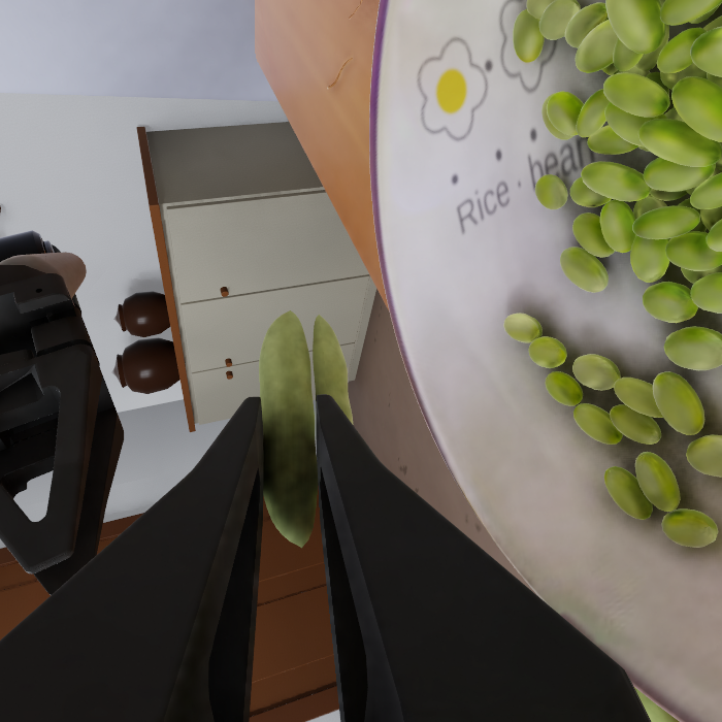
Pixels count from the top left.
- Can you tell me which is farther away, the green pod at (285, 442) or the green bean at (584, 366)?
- The green bean.
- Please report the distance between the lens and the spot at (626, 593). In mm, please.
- 128 mm.
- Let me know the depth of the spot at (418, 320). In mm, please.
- 190 mm.
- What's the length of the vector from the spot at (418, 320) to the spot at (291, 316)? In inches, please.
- 2.8 in.
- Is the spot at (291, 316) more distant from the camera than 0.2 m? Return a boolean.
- False
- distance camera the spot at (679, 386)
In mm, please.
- 120 mm.
